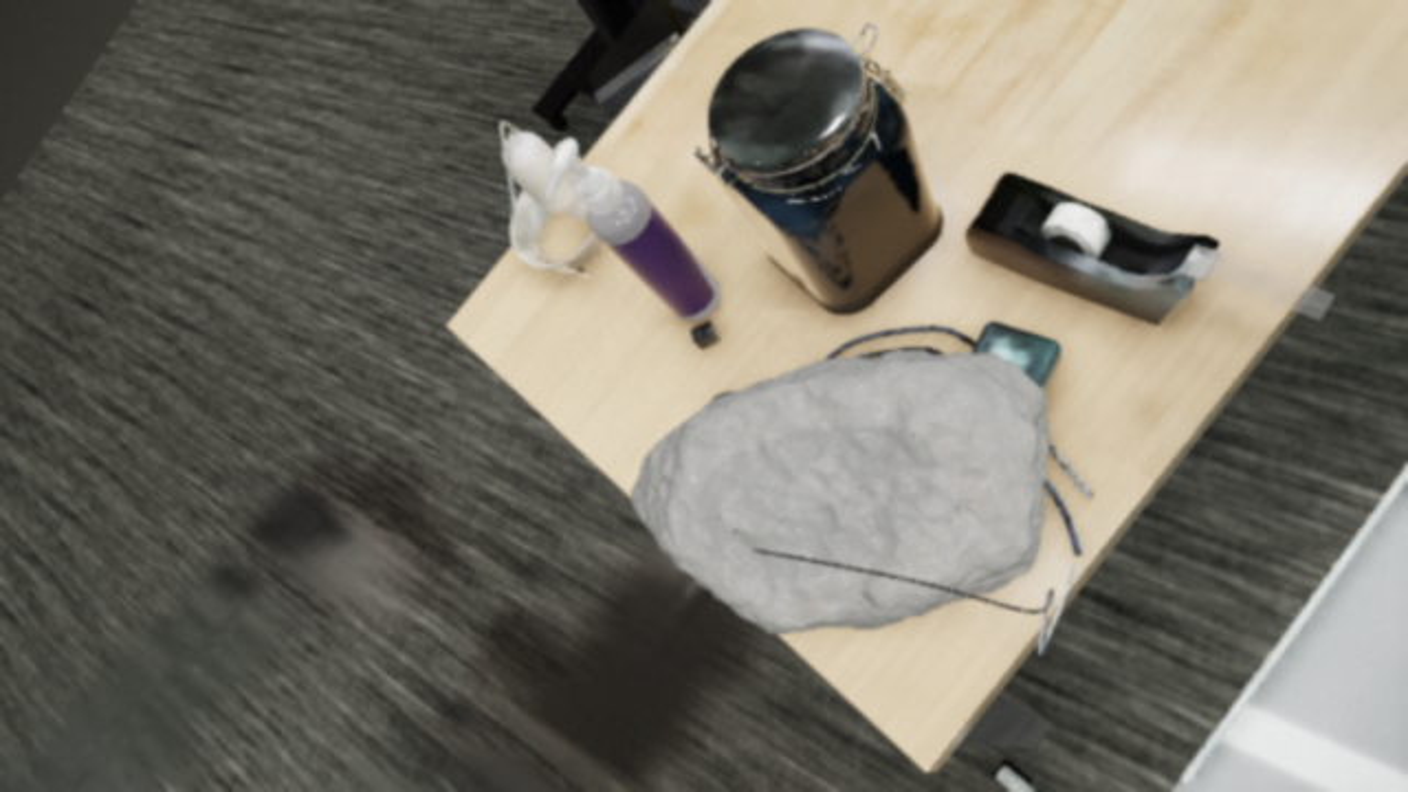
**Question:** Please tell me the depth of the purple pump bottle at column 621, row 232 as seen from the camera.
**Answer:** 61.5 cm

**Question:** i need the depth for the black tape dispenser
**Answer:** 58.0 cm

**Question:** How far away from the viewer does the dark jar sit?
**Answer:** 54.6 cm

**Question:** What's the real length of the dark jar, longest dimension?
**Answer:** 20.2 cm

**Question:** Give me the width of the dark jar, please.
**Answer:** 13.5 cm

